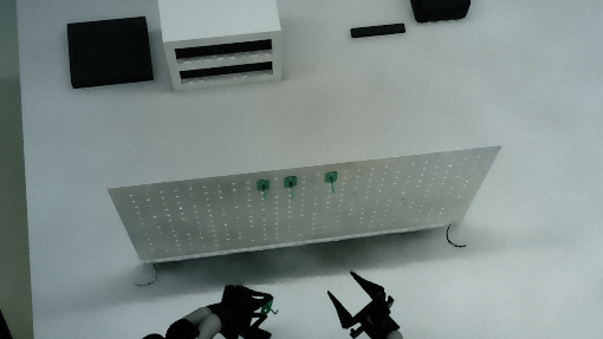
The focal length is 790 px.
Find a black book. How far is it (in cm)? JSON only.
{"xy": [129, 41], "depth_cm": 189.5}
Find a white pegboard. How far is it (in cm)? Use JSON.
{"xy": [142, 193], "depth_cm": 141.2}
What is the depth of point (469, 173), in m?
1.578
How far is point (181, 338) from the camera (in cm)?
143.8
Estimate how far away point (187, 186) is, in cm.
141.7
